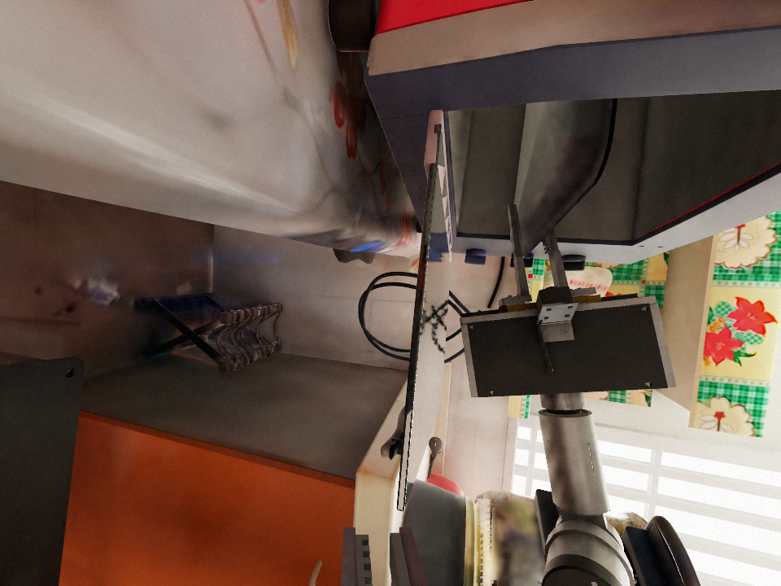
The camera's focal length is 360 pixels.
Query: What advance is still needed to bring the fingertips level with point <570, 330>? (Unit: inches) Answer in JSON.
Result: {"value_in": 8.4}
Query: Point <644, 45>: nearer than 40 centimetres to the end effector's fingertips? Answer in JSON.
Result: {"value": true}
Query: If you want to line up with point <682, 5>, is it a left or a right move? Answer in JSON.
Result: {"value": "right"}
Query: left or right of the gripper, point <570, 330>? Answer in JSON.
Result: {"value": "right"}
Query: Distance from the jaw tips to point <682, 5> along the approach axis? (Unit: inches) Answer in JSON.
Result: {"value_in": 2.3}
